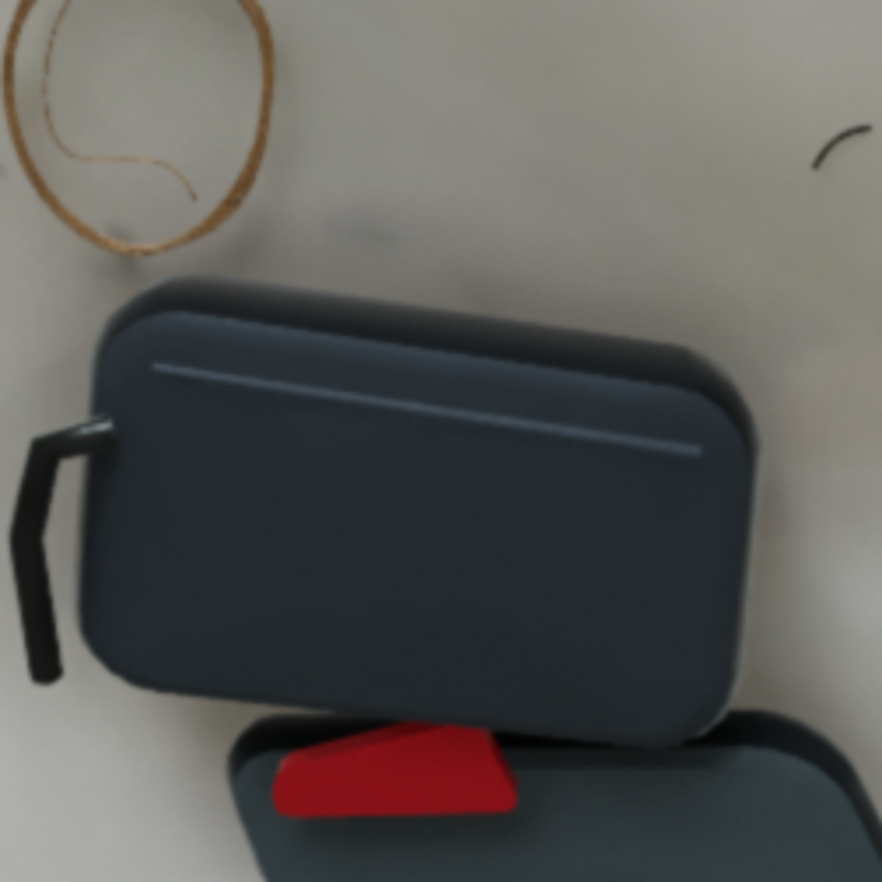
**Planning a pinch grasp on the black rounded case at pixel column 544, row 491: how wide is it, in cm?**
4 centimeters.

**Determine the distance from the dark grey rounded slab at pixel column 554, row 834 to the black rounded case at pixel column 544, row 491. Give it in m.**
0.04 meters.

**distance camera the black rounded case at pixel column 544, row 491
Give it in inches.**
5 inches.

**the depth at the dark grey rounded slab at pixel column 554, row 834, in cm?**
15 centimeters.

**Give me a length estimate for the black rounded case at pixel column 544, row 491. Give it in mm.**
68 millimeters.

